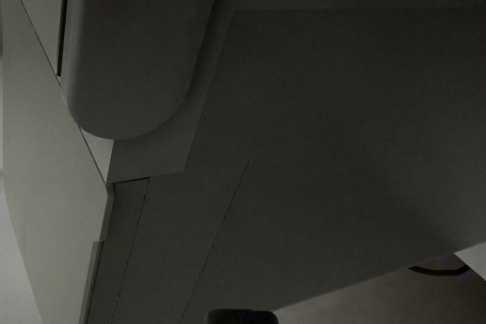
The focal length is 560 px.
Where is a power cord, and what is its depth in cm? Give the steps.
Location: (440, 274)
Edges: (414, 271), (469, 269)
Span in the image = sqrt((469 - 414)^2 + (271 - 269)^2) = 55 px
True span: about 4.6 cm
Depth = focal length * true span / span in the image = 560 * 4.6 / 55 = 46.8 cm
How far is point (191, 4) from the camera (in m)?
0.103
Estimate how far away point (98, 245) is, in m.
0.152
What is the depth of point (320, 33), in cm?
12.9
